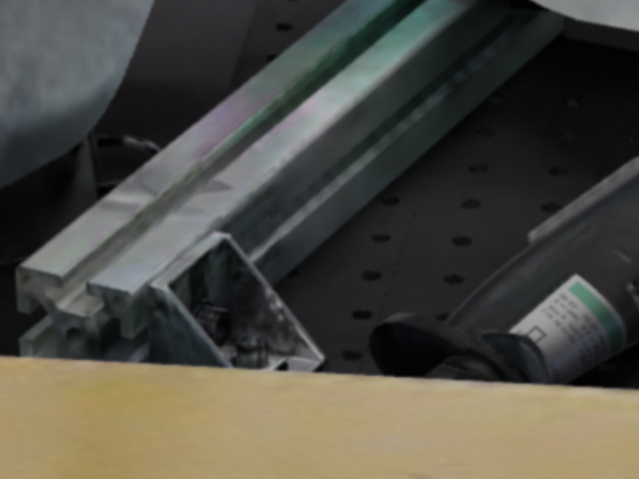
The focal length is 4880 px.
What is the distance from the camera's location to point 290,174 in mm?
1470

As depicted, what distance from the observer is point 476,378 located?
1.362 meters

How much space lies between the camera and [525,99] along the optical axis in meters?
1.593

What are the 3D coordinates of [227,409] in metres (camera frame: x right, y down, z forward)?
(-0.016, 0.030, 0.873)

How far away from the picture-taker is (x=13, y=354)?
4.823 feet

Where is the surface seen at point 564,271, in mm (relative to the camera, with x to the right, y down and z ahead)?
(71, 9, 1405)

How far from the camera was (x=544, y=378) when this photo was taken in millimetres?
1371

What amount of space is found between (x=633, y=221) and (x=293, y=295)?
0.371 feet

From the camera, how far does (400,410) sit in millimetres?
871

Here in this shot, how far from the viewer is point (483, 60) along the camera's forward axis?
1.582 m

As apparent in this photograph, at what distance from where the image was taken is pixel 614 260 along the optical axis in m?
1.413

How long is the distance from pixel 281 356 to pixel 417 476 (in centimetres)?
57.9

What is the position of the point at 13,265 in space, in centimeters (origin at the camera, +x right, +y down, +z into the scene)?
(-9.5, 0.8, 151.9)

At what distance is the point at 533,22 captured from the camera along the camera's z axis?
161.1 cm
